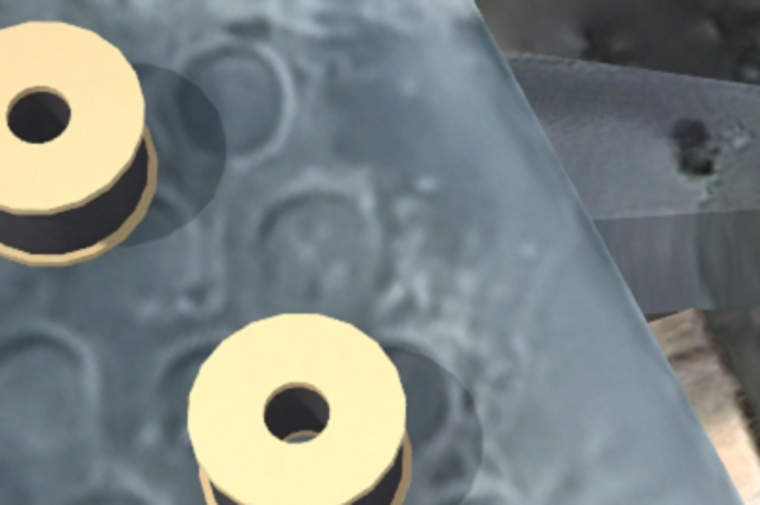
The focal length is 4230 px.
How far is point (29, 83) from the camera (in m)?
0.519
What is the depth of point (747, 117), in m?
1.525
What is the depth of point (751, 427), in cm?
150.4
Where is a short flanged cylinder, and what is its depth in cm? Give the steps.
Location: (293, 358)
Edges: (199, 464), (405, 412)
Size in the image = √((405 - 199)² + (464 - 412)²) = 212 px
True size ≈ 2.5 cm
Depth = focal length × true size / size in the image = 4230 × 2.5 / 212 = 49.9 cm
